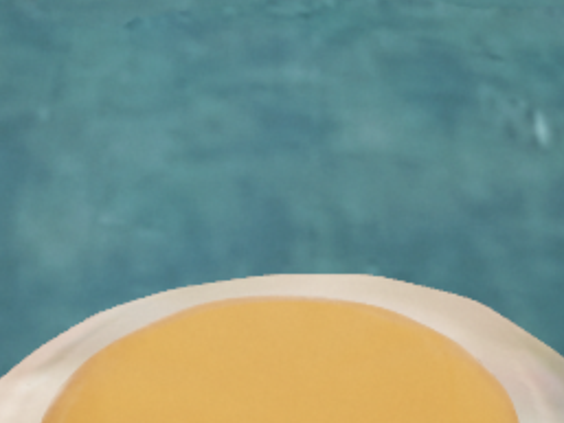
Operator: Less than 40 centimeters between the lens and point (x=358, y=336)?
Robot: yes
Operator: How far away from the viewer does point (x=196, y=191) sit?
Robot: approx. 33 centimeters
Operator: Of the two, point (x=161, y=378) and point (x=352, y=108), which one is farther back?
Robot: point (x=352, y=108)
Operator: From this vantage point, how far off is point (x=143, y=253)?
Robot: approx. 32 centimeters
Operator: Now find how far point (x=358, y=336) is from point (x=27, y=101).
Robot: approx. 20 centimeters
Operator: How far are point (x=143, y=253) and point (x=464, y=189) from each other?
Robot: approx. 9 centimeters
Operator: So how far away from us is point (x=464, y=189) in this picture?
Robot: approx. 33 centimeters
